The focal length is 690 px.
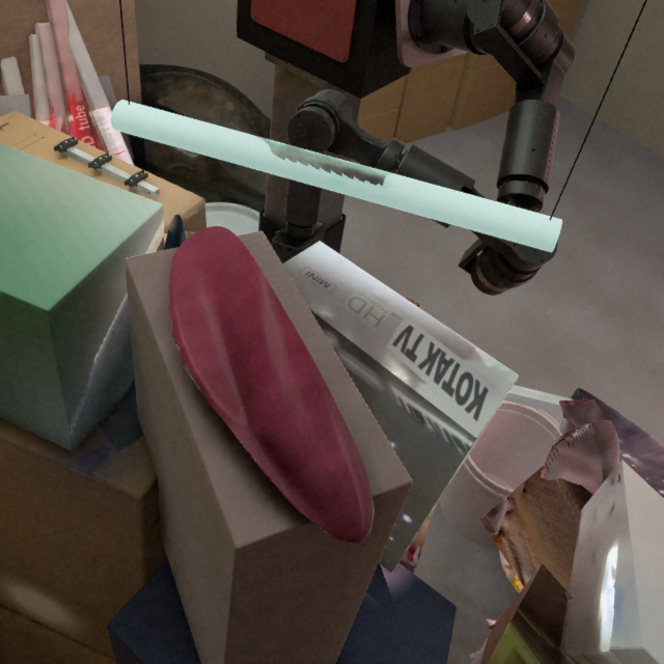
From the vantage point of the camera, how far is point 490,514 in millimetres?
952

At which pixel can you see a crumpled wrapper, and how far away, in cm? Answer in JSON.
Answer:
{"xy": [600, 445], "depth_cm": 74.7}

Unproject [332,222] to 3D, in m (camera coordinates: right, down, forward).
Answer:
(0.001, -0.259, 1.641)

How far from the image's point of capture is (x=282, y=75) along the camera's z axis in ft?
4.510

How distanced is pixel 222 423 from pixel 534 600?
0.472 meters

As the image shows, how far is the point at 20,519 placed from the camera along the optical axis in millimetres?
771

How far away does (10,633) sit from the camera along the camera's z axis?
1.071m

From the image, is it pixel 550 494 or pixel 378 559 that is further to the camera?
pixel 550 494

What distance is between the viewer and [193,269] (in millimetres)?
531

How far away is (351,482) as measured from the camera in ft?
1.325

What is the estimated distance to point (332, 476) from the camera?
0.397m

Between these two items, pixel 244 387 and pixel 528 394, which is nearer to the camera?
pixel 244 387

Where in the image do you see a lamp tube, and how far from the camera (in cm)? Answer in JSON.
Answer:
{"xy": [111, 137], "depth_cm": 195.6}

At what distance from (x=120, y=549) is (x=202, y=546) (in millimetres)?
266

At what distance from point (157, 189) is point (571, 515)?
0.926 meters

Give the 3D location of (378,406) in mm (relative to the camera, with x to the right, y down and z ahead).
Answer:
(42, 67, 628)

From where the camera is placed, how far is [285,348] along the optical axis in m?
0.430

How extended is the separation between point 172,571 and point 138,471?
12.7 centimetres

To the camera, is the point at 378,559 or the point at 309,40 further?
the point at 309,40
